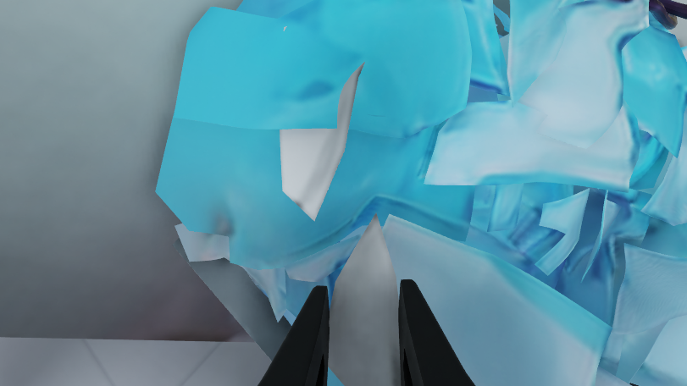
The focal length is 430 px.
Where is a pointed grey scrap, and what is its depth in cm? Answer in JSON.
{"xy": [315, 172], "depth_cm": 13.8}
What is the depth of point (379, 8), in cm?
15.0
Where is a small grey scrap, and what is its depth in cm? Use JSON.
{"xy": [372, 326], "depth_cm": 10.9}
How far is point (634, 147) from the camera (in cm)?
14.8
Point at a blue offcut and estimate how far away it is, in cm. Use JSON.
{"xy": [422, 47], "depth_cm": 14.9}
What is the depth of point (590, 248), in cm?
18.8
